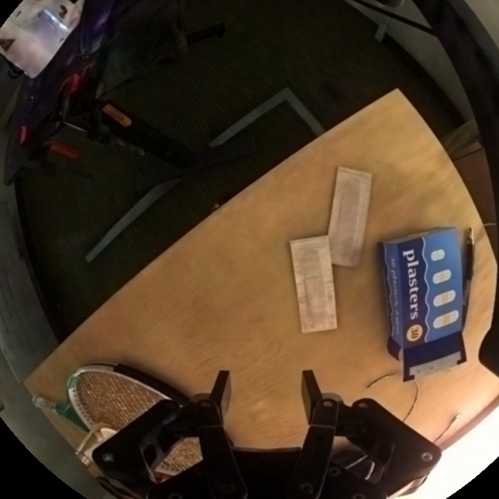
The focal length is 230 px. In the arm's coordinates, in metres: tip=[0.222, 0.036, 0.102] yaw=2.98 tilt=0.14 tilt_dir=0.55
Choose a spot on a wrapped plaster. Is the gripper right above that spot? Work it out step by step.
Wrapped plaster: pixel (342, 216)
Going straight down, the gripper lands at: (274, 334)
Gap right in the image ≈ 0.063 m
Gap up in the image ≈ 0.120 m
Image right, in the arm's axes = (cos(yaw), sin(yaw)) = (cos(2.98), sin(2.98)) = (-0.987, 0.161)
Image up, in the arm's axes = (-sin(yaw), cos(yaw)) = (-0.161, -0.987)
Move = gap right · image right + gap up · image up = 0.063 · (-0.987, 0.161) + 0.120 · (-0.161, -0.987) = (-0.082, -0.108) m
Goal = tip + move = (0.222, 0.036) + (-0.082, -0.108) = (0.140, -0.072) m
Distance to move = √((-0.082)² + (-0.108)²) = 0.136 m
Lined up (within 0.02 m)? 0.136 ≥ 0.02, so no
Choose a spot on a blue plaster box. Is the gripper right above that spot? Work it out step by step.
Blue plaster box: pixel (423, 323)
Going straight down, the gripper lands at: (274, 334)
Gap right in the image ≈ 0.138 m
Gap up in the image ≈ 0.023 m
Image right, in the arm's axes = (cos(yaw), sin(yaw)) = (cos(2.98), sin(2.98)) = (-0.987, 0.161)
Image up, in the arm's axes = (-sin(yaw), cos(yaw)) = (-0.161, -0.987)
Move = gap right · image right + gap up · image up = 0.138 · (-0.987, 0.161) + 0.023 · (-0.161, -0.987) = (-0.140, 0.000) m
Goal = tip + move = (0.222, 0.036) + (-0.140, 0.000) = (0.082, 0.036) m
Distance to move = √((-0.140)² + 0.000²) = 0.140 m
Lined up (within 0.02 m)? 0.140 ≥ 0.02, so no
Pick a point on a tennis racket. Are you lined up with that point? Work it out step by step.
Tennis racket: pixel (132, 373)
Going straight down, the gripper lands at: (274, 334)
Gap right in the image ≈ -0.181 m
Gap up in the image ≈ -0.083 m
Image right, in the arm's axes = (cos(yaw), sin(yaw)) = (cos(2.98), sin(2.98)) = (-0.987, 0.161)
Image up, in the arm's axes = (-sin(yaw), cos(yaw)) = (-0.161, -0.987)
Move = gap right · image right + gap up · image up = -0.181 · (-0.987, 0.161) + (-0.083) · (-0.161, -0.987) = (0.192, 0.053) m
Goal = tip + move = (0.222, 0.036) + (0.192, 0.053) = (0.414, 0.089) m
Distance to move = √(0.192² + 0.053²) = 0.199 m
Lined up (within 0.02 m)? 0.199 ≥ 0.02, so no
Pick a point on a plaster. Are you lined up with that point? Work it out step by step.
Plaster: pixel (309, 270)
Going straight down, the gripper lands at: (274, 334)
Gap right in the image ≈ 0.032 m
Gap up in the image ≈ 0.069 m
Image right, in the arm's axes = (cos(yaw), sin(yaw)) = (cos(2.98), sin(2.98)) = (-0.987, 0.161)
Image up, in the arm's axes = (-sin(yaw), cos(yaw)) = (-0.161, -0.987)
Move = gap right · image right + gap up · image up = 0.032 · (-0.987, 0.161) + 0.069 · (-0.161, -0.987) = (-0.043, -0.063) m
Goal = tip + move = (0.222, 0.036) + (-0.043, -0.063) = (0.179, -0.027) m
Distance to move = √((-0.043)² + (-0.063)²) = 0.076 m
Lined up (within 0.02 m)? 0.076 ≥ 0.02, so no
